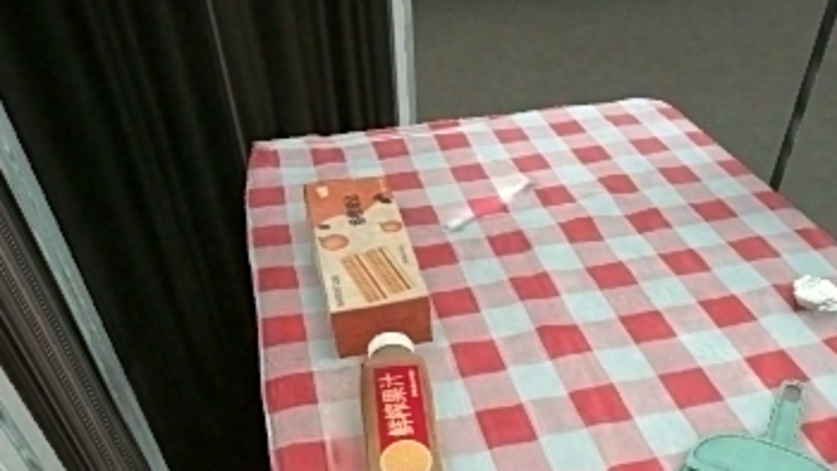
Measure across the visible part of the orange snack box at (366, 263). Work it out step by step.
Physical size: about 8.9 cm
Edge pixels: (318, 275), (413, 252)
Apparent size = sqrt((413 - 318)^2 + (275 - 252)^2) = 98 px
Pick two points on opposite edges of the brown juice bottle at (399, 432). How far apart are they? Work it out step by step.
Physical size: about 5.2 cm
Edge pixels: (363, 436), (437, 429)
Apparent size = sqrt((437 - 363)^2 + (436 - 429)^2) = 74 px
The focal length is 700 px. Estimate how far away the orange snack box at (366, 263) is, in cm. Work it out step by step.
Depth = focal length * physical size / apparent size = 700 * 8.9 / 98 = 63.6 cm
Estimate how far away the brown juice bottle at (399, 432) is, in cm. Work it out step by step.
Depth = focal length * physical size / apparent size = 700 * 5.2 / 74 = 49.2 cm
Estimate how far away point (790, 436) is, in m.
0.537
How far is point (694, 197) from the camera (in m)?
0.814
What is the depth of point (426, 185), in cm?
83.7
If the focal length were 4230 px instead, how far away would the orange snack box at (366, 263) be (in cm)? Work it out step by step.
Depth = focal length * physical size / apparent size = 4230 * 8.9 / 98 = 384.2 cm
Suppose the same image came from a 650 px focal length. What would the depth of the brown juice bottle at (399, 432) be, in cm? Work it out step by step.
Depth = focal length * physical size / apparent size = 650 * 5.2 / 74 = 45.7 cm
